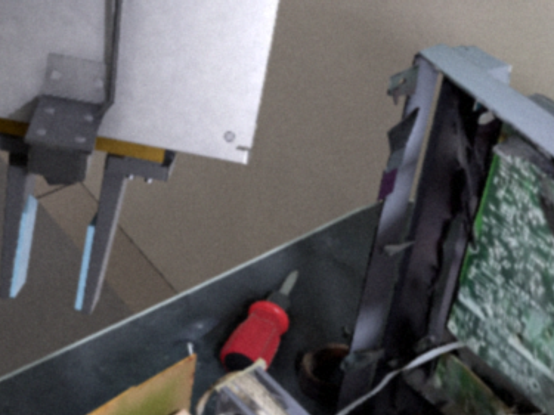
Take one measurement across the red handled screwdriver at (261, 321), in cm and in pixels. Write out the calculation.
Real size ≈ 2.7 cm
Edge pixels: (248, 312), (282, 334)
Apparent size = sqrt((282 - 248)^2 + (334 - 312)^2) = 40 px
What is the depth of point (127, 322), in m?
1.044
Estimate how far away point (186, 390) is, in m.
0.776
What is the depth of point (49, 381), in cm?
100.8
